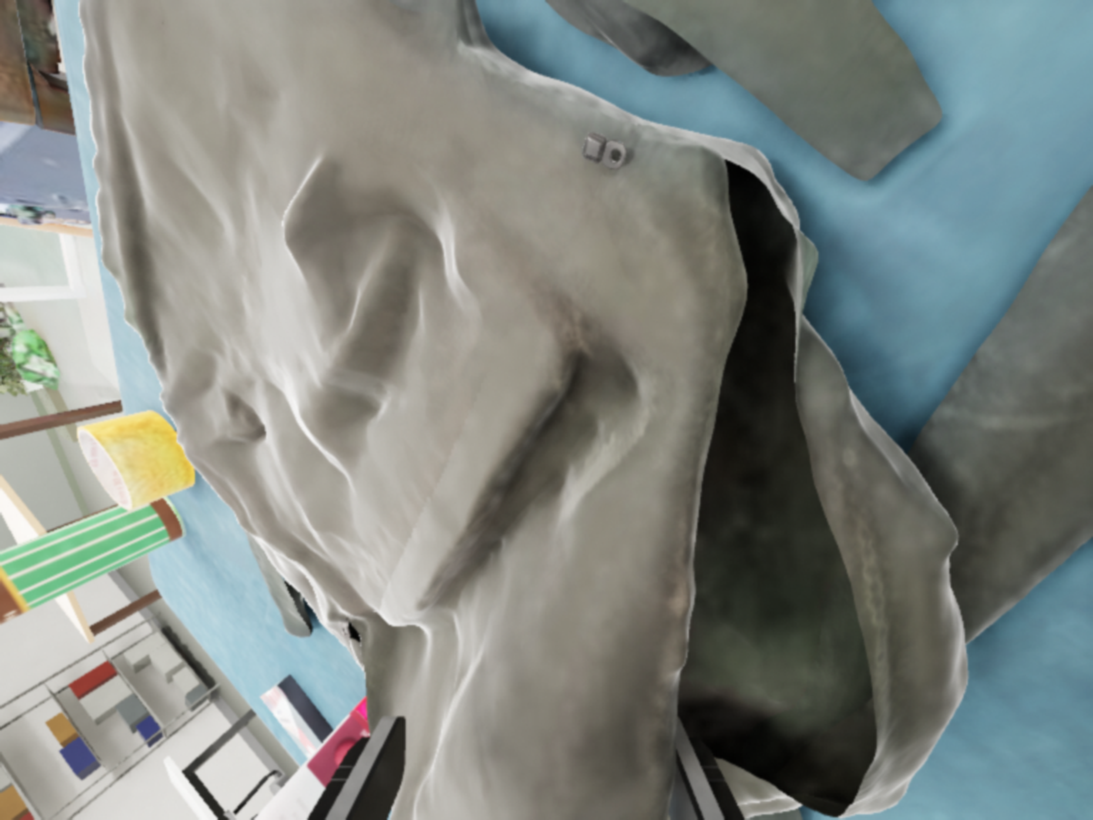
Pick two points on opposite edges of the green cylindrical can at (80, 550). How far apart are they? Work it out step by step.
True size ≈ 6.3 cm
Opposite edges: (69, 525), (94, 579)
Size in pixels = sqrt((94 - 69)^2 + (579 - 525)^2) = 60 px
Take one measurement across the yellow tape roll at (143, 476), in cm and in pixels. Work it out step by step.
True size ≈ 8.5 cm
Opposite edges: (121, 417), (154, 500)
Size in pixels = sqrt((154 - 121)^2 + (500 - 417)^2) = 89 px
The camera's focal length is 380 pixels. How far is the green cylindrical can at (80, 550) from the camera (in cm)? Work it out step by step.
Distance from the camera = focal length * true size / size in pixels = 380 * 6.3 / 60 = 39.9 cm
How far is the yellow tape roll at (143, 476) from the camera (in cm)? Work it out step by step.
Distance from the camera = focal length * true size / size in pixels = 380 * 8.5 / 89 = 36.3 cm
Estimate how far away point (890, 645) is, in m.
0.093
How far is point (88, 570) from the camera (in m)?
0.396
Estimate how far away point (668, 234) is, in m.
0.078
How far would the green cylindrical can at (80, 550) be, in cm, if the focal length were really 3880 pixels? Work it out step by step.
Distance from the camera = focal length * true size / size in pixels = 3880 * 6.3 / 60 = 407.4 cm
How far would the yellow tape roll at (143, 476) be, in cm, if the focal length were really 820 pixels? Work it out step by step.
Distance from the camera = focal length * true size / size in pixels = 820 * 8.5 / 89 = 78.3 cm
